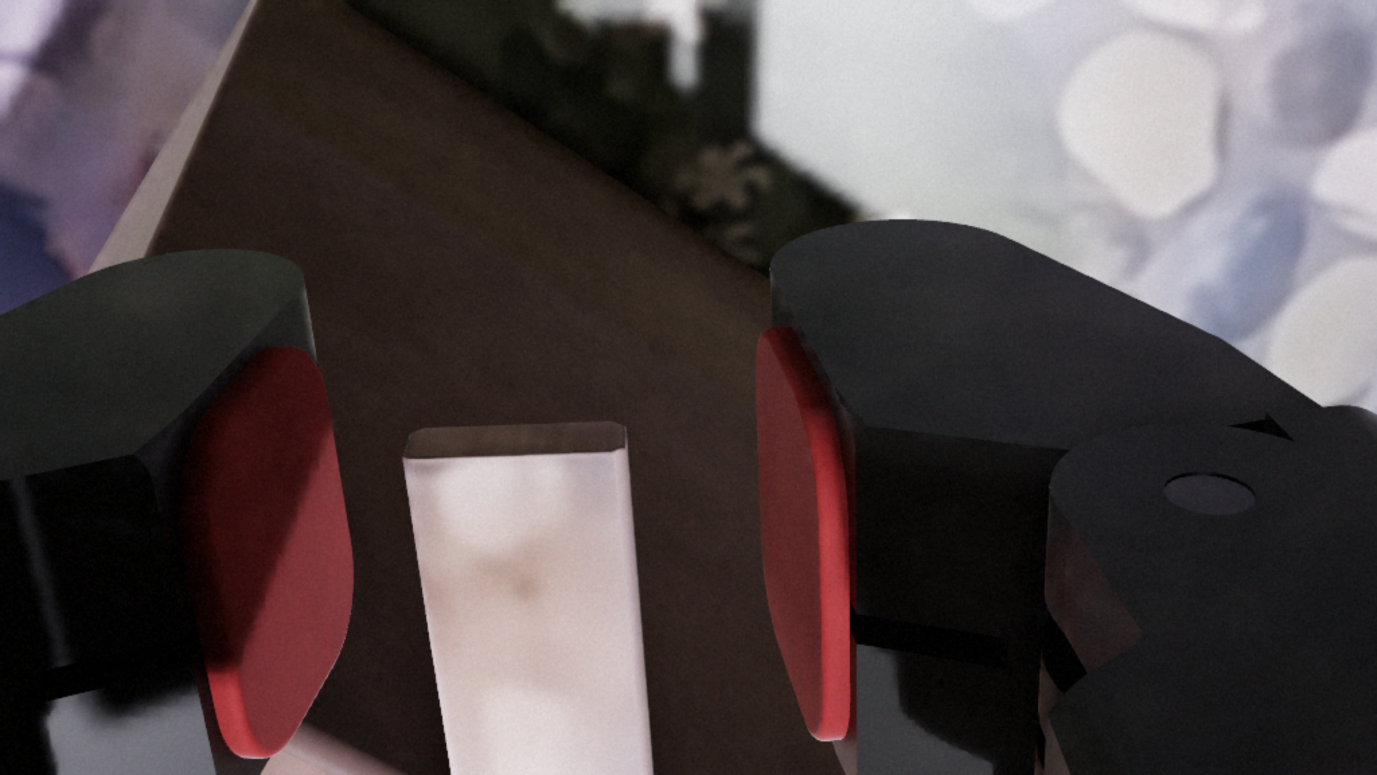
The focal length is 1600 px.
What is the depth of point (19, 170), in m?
0.427
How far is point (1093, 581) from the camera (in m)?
0.102
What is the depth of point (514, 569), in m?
0.177
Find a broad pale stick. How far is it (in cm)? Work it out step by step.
Location: (534, 538)
Endpoints: (424, 610), (639, 593)
Size in pixels = √((639 − 424)² + (610 − 593)²) = 216 px
Actual size ≈ 2.4 cm
Depth = focal length × actual size ÷ size in pixels = 1600 × 2.4 ÷ 216 = 17.8 cm
